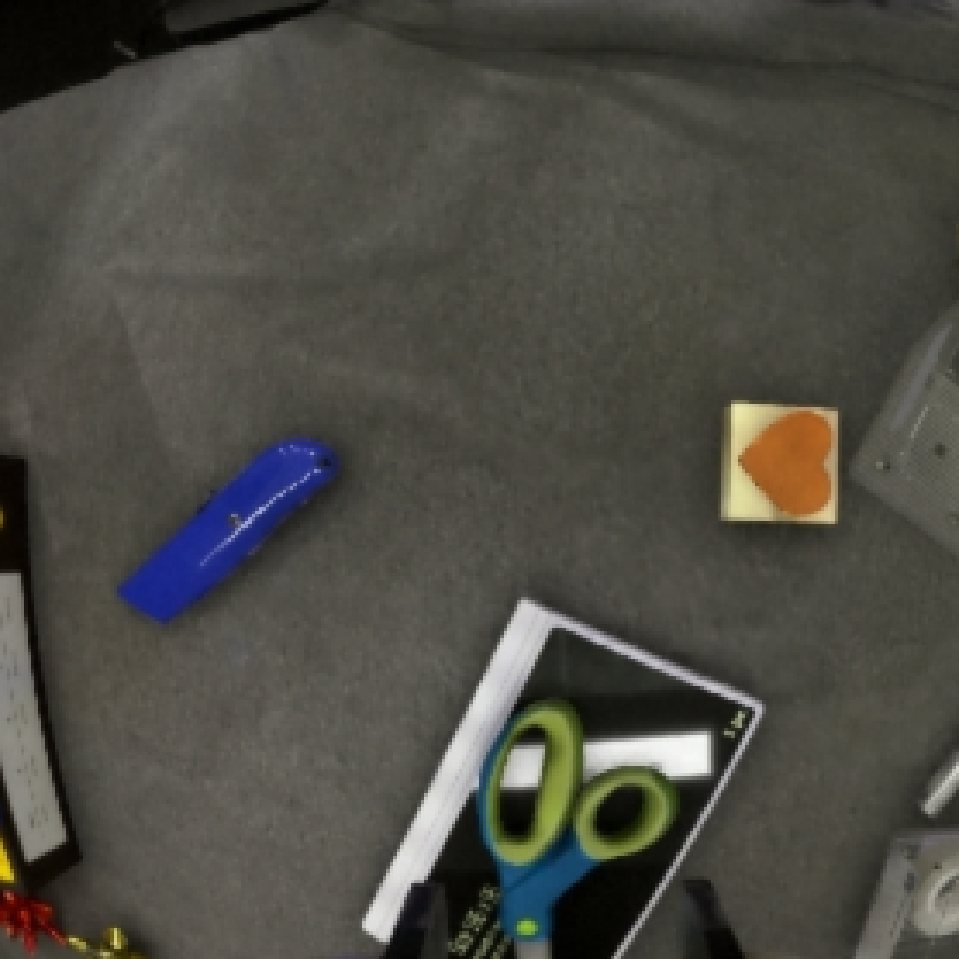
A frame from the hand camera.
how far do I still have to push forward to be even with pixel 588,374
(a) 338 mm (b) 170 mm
(b)
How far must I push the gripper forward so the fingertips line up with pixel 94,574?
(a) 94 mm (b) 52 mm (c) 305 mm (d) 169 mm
(d)
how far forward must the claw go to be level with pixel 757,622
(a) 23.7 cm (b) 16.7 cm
(b)
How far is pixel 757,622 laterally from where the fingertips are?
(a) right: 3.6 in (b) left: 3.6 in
(a)
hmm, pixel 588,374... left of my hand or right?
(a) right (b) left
(a)
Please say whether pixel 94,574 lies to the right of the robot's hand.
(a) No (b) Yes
(a)
